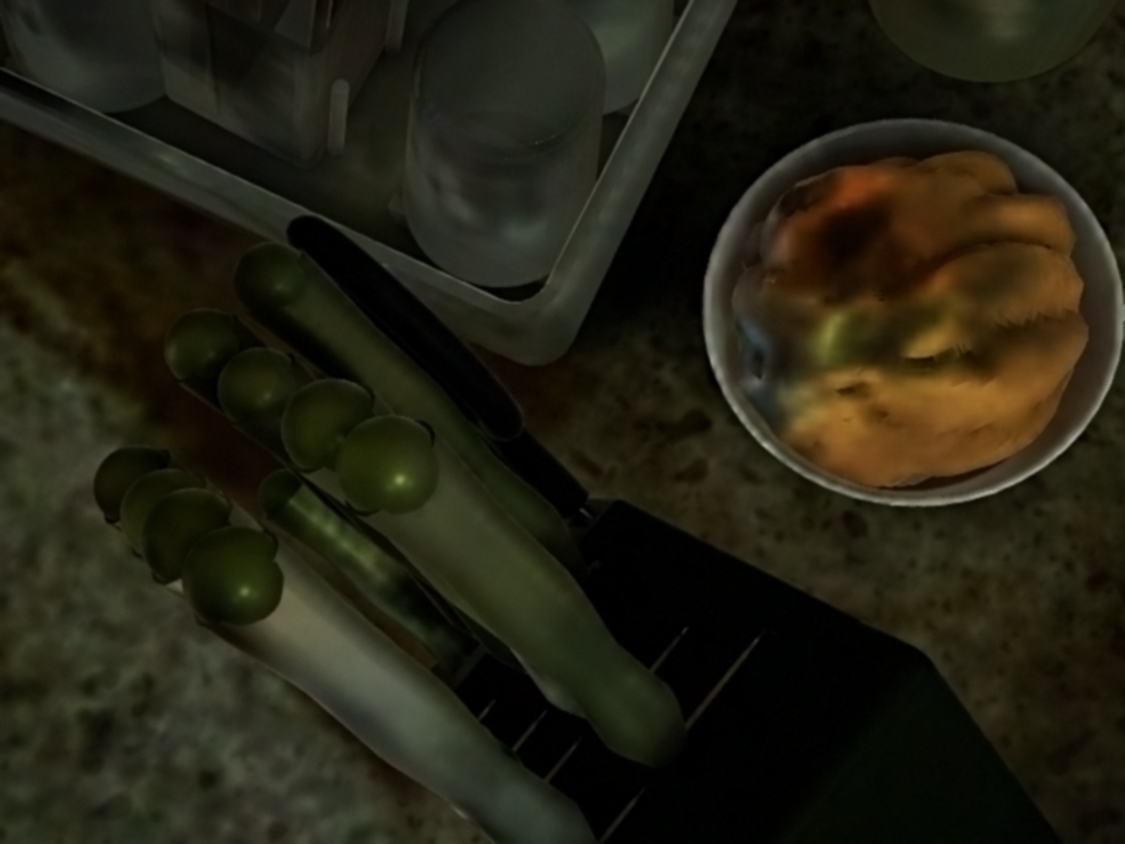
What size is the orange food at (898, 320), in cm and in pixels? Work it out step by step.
Physical size ≈ 11.2 cm
Endpoints: (738, 337), (1078, 303)
Size in pixels = √((1078 − 738)² + (337 − 303)²) = 342 px
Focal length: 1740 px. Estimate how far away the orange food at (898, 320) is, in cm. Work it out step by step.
Depth = focal length × physical size ÷ size in pixels = 1740 × 11.2 ÷ 342 = 57.0 cm
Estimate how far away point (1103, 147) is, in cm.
67.0
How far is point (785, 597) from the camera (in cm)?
42.3
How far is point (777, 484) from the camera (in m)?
0.643
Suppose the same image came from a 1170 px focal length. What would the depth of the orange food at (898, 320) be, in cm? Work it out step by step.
Depth = focal length × physical size ÷ size in pixels = 1170 × 11.2 ÷ 342 = 38.3 cm
